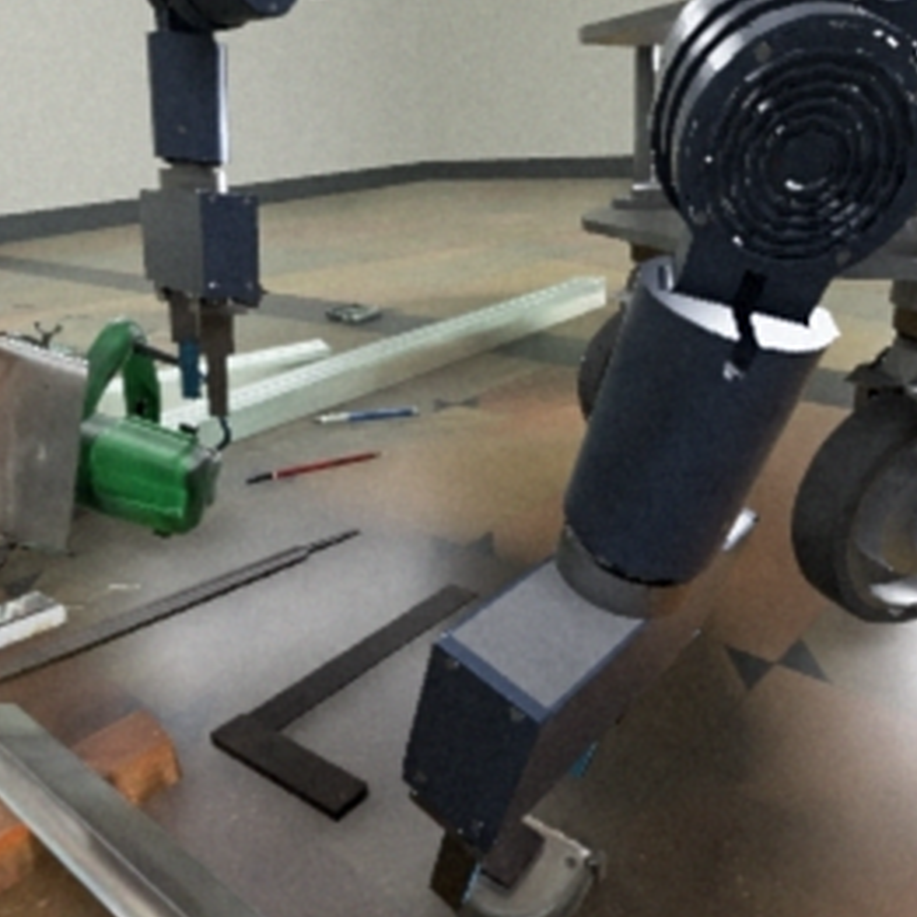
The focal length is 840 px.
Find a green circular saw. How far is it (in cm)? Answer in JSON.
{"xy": [29, 453], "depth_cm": 78.6}
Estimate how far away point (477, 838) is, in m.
0.29
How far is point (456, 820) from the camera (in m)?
0.29
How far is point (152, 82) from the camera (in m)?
0.62
